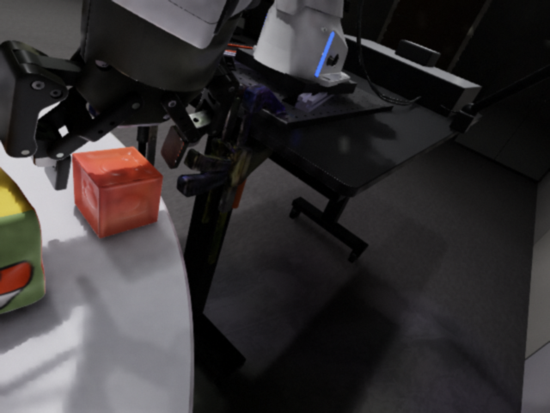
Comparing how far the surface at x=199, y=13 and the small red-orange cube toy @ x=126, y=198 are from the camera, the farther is the small red-orange cube toy @ x=126, y=198.
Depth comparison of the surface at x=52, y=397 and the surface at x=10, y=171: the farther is the surface at x=10, y=171.
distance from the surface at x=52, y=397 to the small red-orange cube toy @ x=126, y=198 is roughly 15 centimetres
